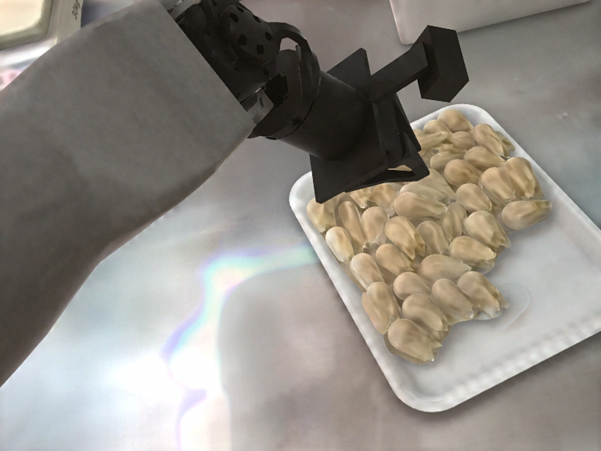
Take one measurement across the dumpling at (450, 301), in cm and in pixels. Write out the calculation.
Real span ≈ 4.6 cm
Endpoints: (434, 283), (468, 320)
Span in pixels = √((468 - 434)² + (320 - 283)²) = 50 px
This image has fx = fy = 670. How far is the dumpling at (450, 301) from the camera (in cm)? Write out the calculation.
Depth = focal length × real span / span in pixels = 670 × 4.6 / 50 = 61.6 cm
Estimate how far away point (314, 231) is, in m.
0.73
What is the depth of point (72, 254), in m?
0.27
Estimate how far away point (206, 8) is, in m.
0.39
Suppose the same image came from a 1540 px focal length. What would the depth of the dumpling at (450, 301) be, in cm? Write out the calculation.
Depth = focal length × real span / span in pixels = 1540 × 4.6 / 50 = 141.7 cm
